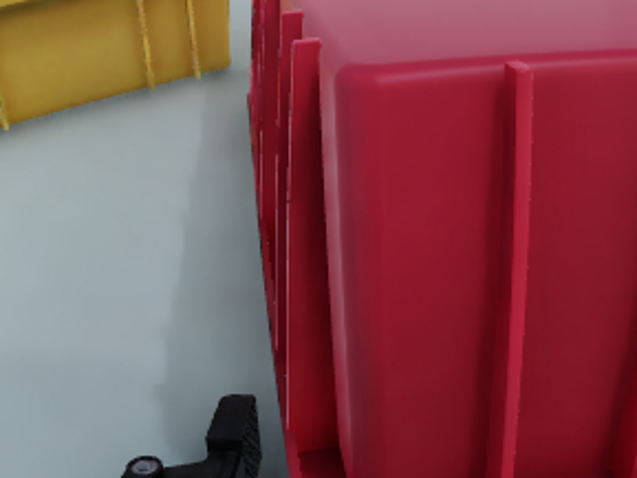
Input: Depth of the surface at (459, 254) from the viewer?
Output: 0.082 m
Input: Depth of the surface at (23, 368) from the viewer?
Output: 0.195 m
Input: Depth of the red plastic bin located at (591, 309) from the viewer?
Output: 0.089 m
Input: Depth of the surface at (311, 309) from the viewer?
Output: 0.105 m
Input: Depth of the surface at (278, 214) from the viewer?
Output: 0.122 m
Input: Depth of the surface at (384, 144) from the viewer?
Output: 0.074 m
